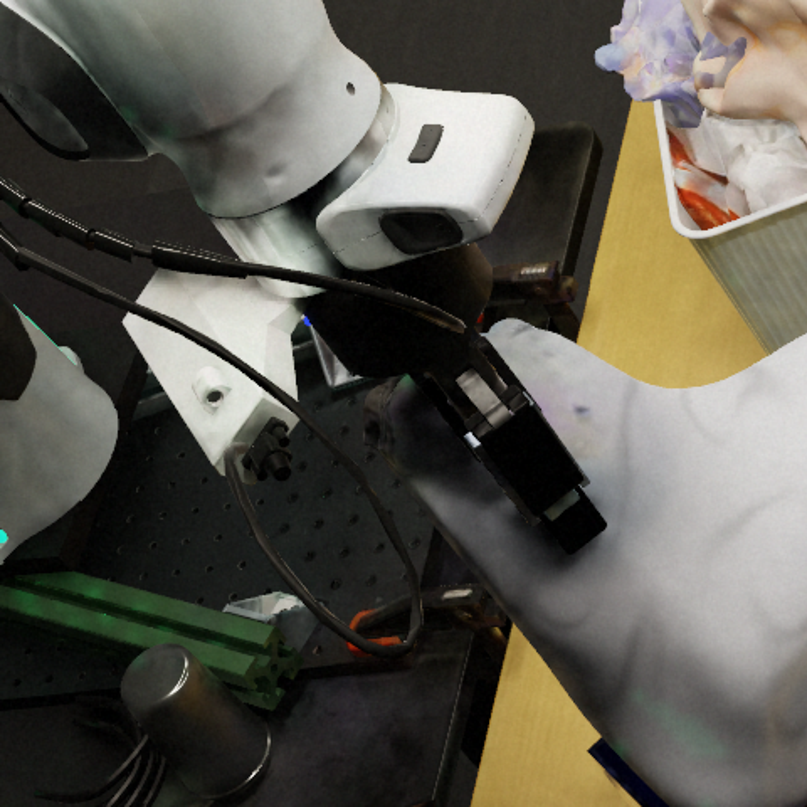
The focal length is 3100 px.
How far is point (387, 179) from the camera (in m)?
1.21
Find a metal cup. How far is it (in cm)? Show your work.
Location: (210, 730)
Edges: (132, 662), (251, 781)
Size in the image = sqrt((251 - 132)^2 + (781 - 662)^2) = 168 px
Physical size ≈ 10.7 cm
Depth = focal length * physical size / size in the image = 3100 * 10.7 / 168 = 197.4 cm
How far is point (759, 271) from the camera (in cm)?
183.9
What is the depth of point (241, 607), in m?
1.95
